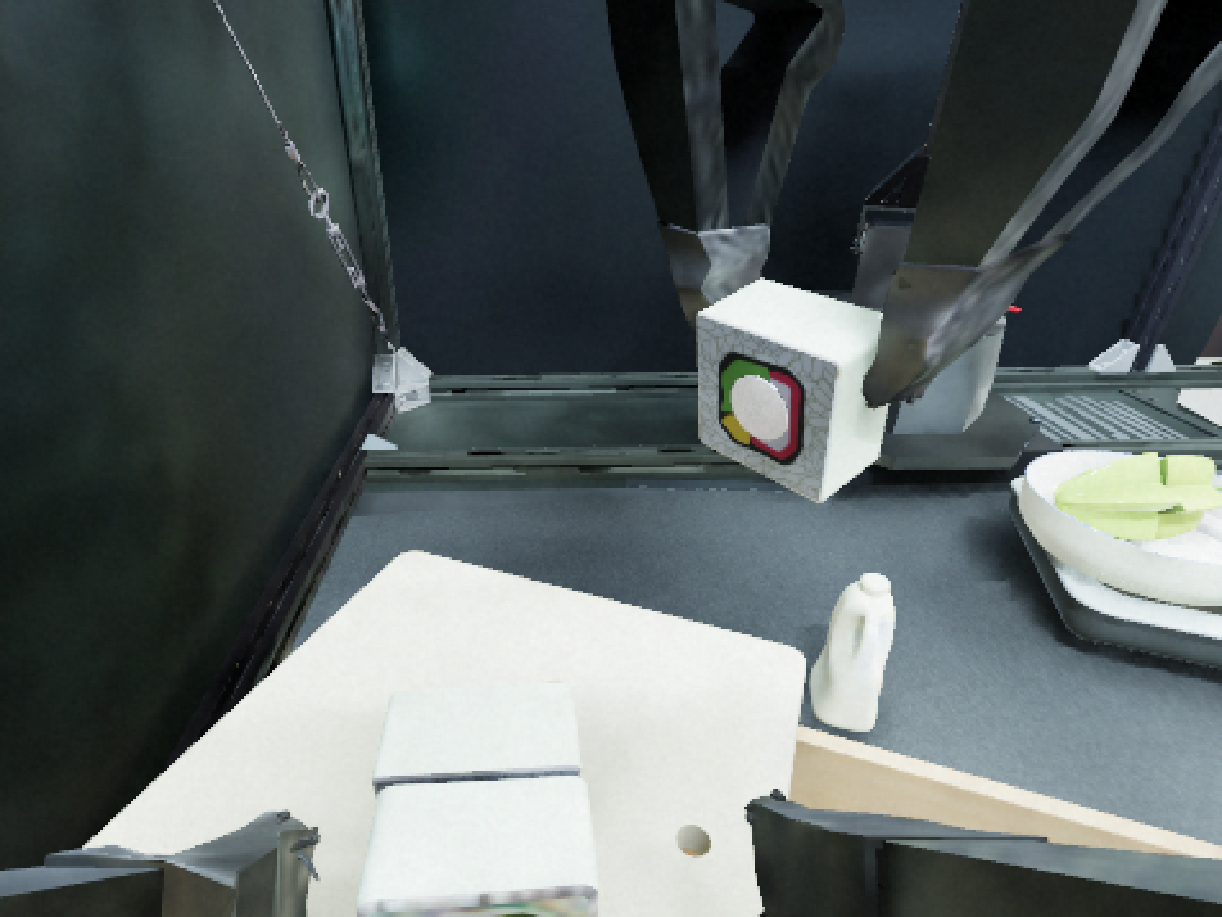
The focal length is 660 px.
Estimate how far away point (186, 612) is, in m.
0.299
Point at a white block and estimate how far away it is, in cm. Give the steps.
Position in the image: (437, 900)
Edges: (357, 906), (600, 892)
Size in pixels = √((600 − 357)² + (906 − 892)²) = 243 px
Actual size ≈ 3.6 cm
Depth = focal length × actual size ÷ size in pixels = 660 × 3.6 ÷ 243 = 9.8 cm
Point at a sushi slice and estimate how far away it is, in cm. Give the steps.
Position in the image: (786, 427)
Edges: (790, 288), (794, 490)
Size in pixels = √((794 − 790)² + (490 − 288)²) = 202 px
Actual size ≈ 4.5 cm
Depth = focal length × actual size ÷ size in pixels = 660 × 4.5 ÷ 202 = 14.7 cm
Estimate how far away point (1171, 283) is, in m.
0.632
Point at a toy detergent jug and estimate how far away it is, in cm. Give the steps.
Position in the image: (856, 617)
Edges: (836, 726), (869, 573)
Size in pixels = √((869 − 836)² + (726 − 573)²) = 157 px
Actual size ≈ 7.2 cm
Depth = focal length × actual size ÷ size in pixels = 660 × 7.2 ÷ 157 = 30.3 cm
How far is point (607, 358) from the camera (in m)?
0.706
